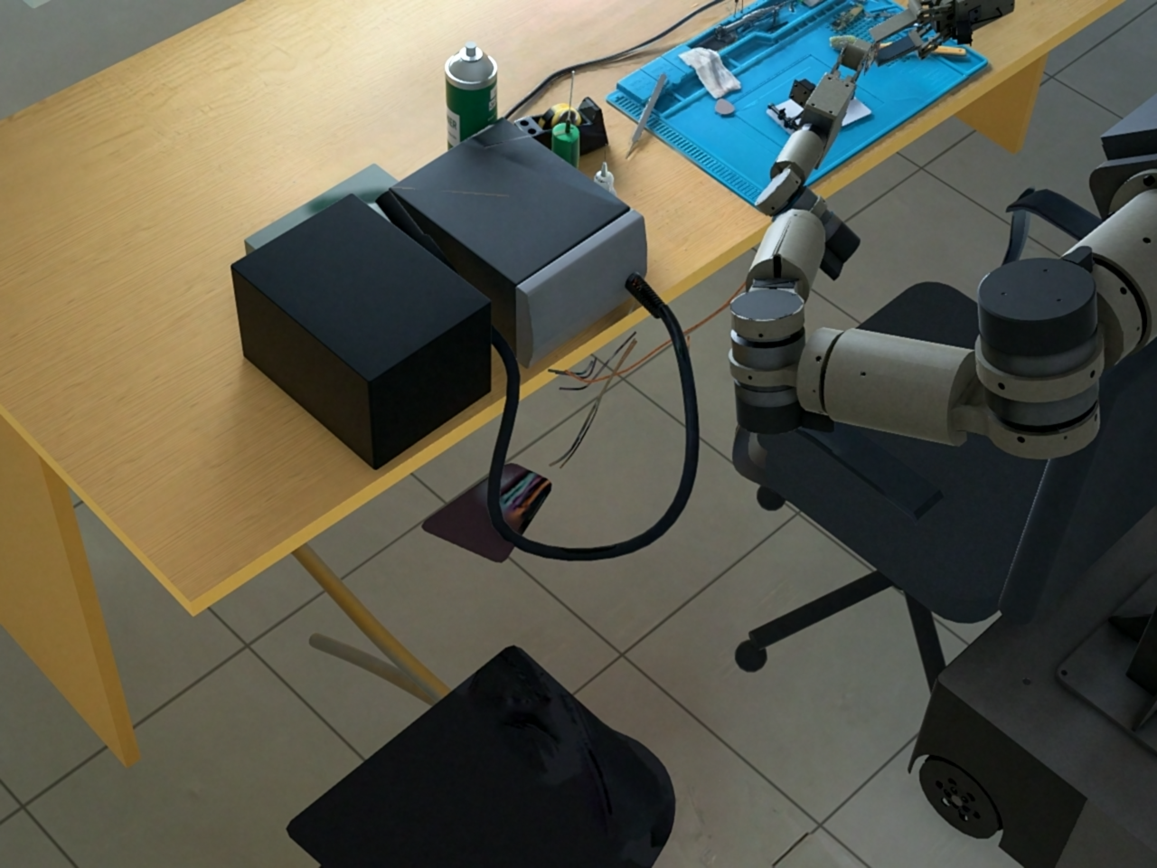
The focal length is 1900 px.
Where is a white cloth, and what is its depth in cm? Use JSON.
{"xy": [719, 85], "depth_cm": 258.9}
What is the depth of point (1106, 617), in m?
2.639
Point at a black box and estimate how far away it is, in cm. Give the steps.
Location: (371, 354)
Opposite edges: (268, 242), (462, 411)
Apparent size = sqrt((462 - 268)**2 + (411 - 242)**2) = 257 px
Actual size ~ 29.1 cm
Depth = focal length * actual size / apparent size = 1900 * 29.1 / 257 = 215.1 cm
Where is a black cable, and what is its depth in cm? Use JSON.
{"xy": [628, 51], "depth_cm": 262.6}
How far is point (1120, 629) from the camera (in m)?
2.613
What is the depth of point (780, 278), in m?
2.053
